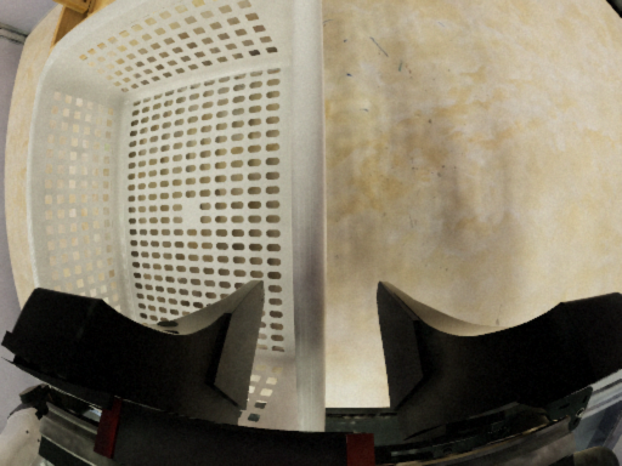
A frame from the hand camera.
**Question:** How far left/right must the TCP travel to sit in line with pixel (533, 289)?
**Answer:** That's 194 millimeters to the right.

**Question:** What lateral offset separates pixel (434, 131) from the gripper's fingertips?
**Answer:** Looks like 90 millimeters to the right.

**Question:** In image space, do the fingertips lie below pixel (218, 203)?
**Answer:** Yes.

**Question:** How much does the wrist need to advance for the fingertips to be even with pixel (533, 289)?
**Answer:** 23 millimeters from the fingertips.

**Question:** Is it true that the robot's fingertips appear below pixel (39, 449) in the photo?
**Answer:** No.

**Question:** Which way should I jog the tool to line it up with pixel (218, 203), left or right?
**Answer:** Going by the photo, left.

